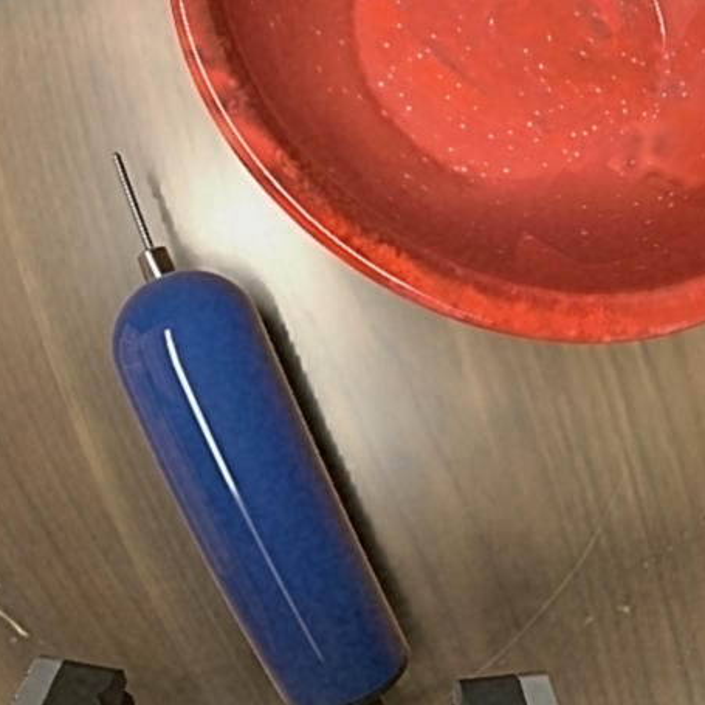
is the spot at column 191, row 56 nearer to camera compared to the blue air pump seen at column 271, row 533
yes
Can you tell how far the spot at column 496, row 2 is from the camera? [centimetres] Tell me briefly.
Roughly 14.6 centimetres.
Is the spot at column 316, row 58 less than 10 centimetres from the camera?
no
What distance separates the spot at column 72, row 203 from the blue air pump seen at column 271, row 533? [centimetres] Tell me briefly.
It comes to 10.1 centimetres.
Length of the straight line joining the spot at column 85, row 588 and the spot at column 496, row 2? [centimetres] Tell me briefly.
My estimate is 20.5 centimetres.
